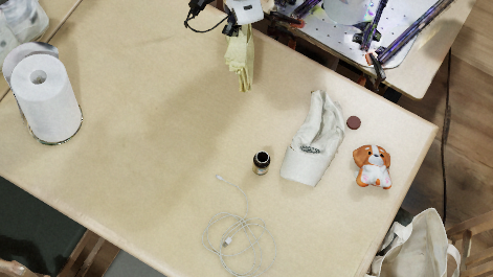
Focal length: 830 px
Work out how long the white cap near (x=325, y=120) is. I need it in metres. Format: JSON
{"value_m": 0.26}
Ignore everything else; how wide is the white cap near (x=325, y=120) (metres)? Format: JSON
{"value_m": 0.12}
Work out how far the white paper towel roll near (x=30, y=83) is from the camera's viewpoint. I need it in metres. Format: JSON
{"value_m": 2.07}
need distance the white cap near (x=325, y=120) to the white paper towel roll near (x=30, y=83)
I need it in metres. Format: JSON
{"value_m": 0.82}
